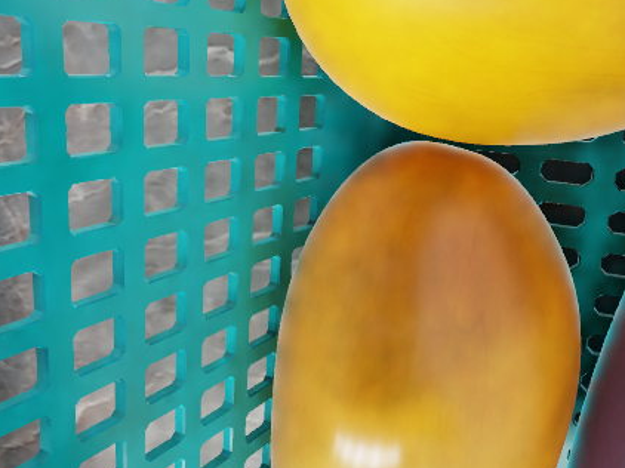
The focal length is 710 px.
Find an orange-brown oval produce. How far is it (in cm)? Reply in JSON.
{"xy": [443, 388], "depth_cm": 11.7}
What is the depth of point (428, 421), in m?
0.12
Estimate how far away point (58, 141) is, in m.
0.09
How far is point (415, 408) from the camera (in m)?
0.12
